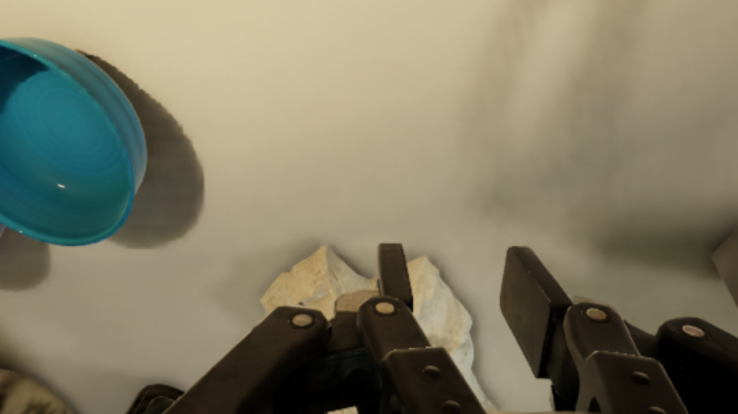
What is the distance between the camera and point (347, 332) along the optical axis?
0.124m

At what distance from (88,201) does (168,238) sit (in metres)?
0.052

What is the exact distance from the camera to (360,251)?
32.5 centimetres

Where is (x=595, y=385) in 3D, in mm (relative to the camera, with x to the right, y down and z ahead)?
(41, 32, 101)

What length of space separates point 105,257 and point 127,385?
0.140 m

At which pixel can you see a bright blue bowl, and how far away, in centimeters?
(62, 189), 32.5 centimeters

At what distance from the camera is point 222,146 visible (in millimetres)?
301

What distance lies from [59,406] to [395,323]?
0.469 meters

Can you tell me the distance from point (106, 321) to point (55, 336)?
0.059 meters

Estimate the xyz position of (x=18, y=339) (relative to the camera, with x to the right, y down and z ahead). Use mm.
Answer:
(-287, 108, 439)

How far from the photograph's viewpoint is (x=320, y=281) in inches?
12.45

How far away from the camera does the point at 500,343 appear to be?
34.6 cm

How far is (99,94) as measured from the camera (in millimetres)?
257

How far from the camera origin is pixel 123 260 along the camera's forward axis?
1.200 ft

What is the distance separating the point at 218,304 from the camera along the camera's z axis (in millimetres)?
373

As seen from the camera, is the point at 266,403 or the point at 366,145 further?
the point at 366,145

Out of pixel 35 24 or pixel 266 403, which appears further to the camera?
pixel 35 24

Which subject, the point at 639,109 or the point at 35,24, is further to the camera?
the point at 35,24
